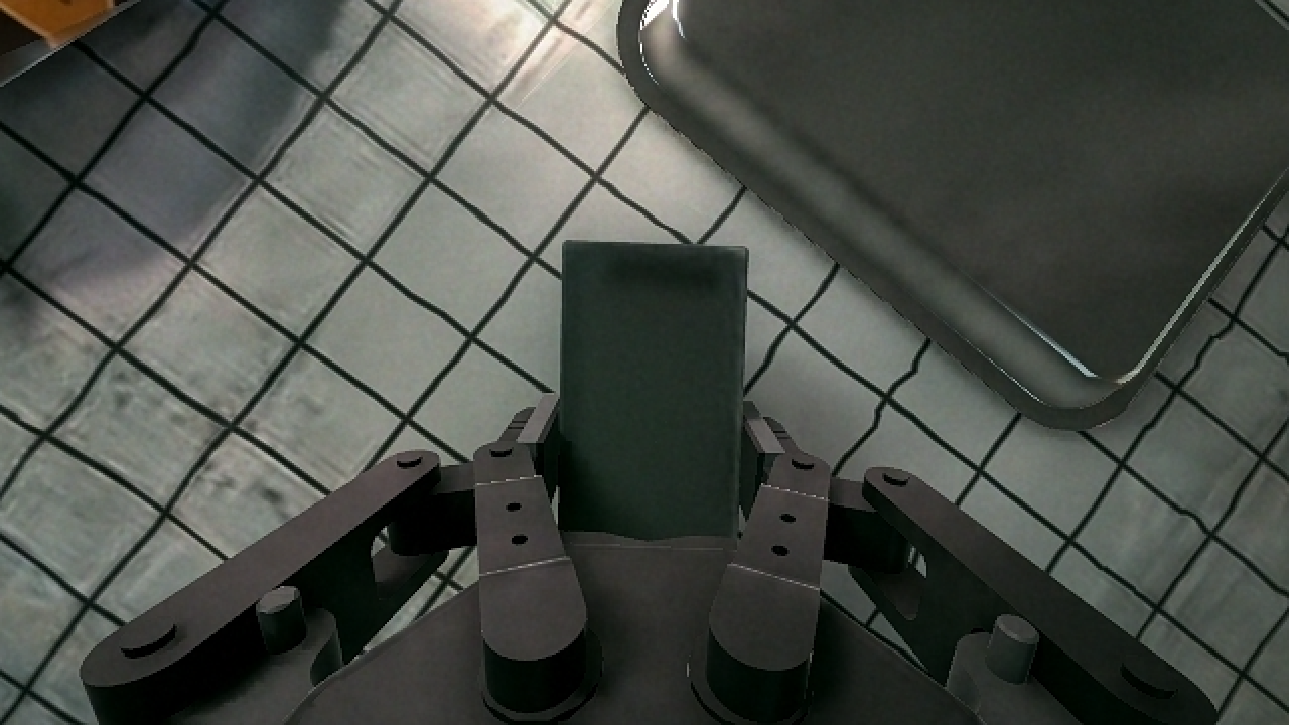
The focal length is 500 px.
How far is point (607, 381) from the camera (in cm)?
13.3
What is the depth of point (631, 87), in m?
0.190
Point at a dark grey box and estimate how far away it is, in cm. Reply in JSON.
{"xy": [665, 371], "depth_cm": 13.3}
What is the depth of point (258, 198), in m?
0.181
